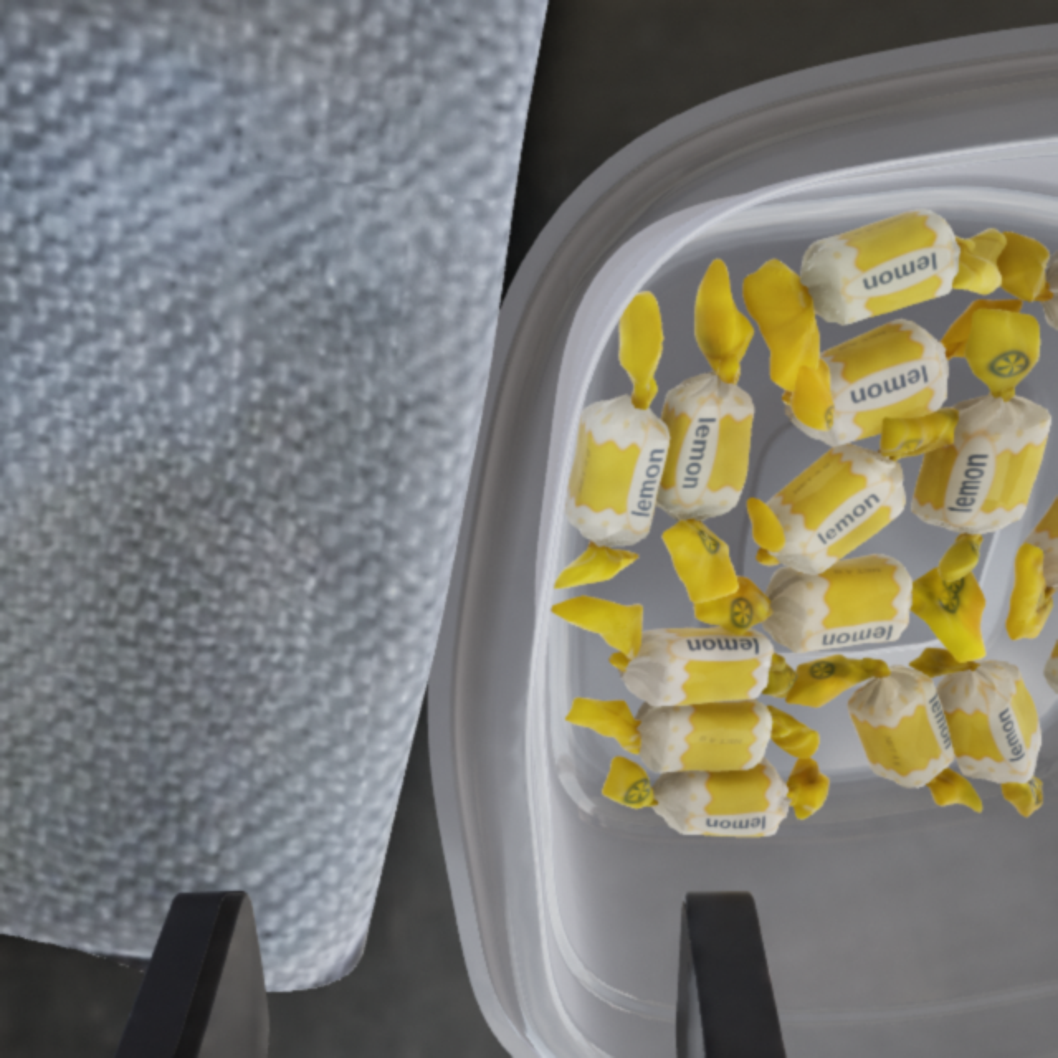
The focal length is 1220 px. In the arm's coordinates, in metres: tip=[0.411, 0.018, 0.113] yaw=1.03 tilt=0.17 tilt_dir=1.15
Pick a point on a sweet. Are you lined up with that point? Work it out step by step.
Sweet: pixel (645, 668)
Going straight down, the gripper lands at: (399, 572)
Offset right in the picture: about 0.044 m
Offset up in the picture: about -0.023 m
Picture right, in the arm's axes = (cos(yaw), sin(yaw)) = (cos(1.03), sin(1.03)) = (0.515, 0.857)
Picture up, in the arm's axes = (-sin(yaw), cos(yaw)) = (-0.857, 0.515)
Move = offset right * picture right + offset up * picture up = 0.044 * (0.515, 0.857) + (-0.023) * (-0.857, 0.515) = (0.042, 0.026) m
New position = tip + move = (0.411, 0.018) + (0.042, 0.026) = (0.453, 0.044) m
Distance to move = sqrt(0.042^2 + 0.026^2) = 0.049 m
Lined up (within 0.02 m)? 0.049 >= 0.02, so no
